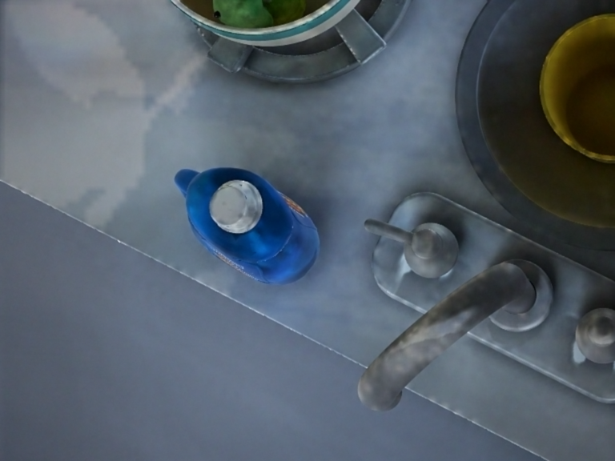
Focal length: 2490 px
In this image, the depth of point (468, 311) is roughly 4 feet.
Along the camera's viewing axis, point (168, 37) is 4 feet out.
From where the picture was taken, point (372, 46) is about 4 feet away.
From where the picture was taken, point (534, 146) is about 4 feet away.
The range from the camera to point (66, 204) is 4 feet.
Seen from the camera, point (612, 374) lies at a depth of 4 feet.
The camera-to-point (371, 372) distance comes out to 4 feet.
